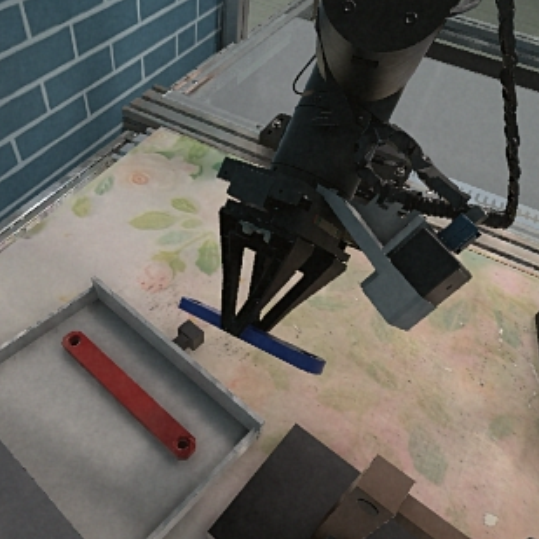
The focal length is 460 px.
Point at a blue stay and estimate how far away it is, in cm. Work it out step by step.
Pixel: (260, 339)
Edge pixels: (242, 331), (322, 369)
Span in pixels = sqrt((322 - 242)^2 + (369 - 331)^2) = 89 px
Real span: about 5.8 cm
Distance from the camera = focal length * real span / span in pixels = 460 * 5.8 / 89 = 30.0 cm
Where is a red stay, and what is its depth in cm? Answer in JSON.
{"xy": [124, 396], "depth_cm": 38.2}
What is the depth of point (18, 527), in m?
0.290
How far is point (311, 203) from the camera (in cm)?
25.5
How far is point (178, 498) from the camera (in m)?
0.347
